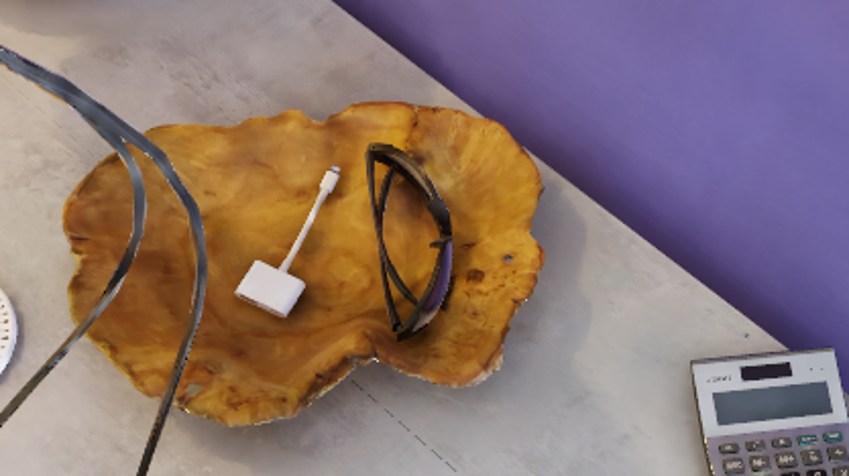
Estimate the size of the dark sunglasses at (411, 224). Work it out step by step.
Real span: about 11.8 cm
Opposite edges: (400, 148), (427, 323)
Span in pixels = sqrt((427 - 400)^2 + (323 - 148)^2) = 177 px
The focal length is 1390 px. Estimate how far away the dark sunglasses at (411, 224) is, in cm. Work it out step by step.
Depth = focal length * real span / span in pixels = 1390 * 11.8 / 177 = 92.7 cm
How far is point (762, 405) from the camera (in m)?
0.910
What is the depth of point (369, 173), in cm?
92.5
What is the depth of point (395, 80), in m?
1.051
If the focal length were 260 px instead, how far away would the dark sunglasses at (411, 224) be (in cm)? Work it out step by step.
Depth = focal length * real span / span in pixels = 260 * 11.8 / 177 = 17.3 cm
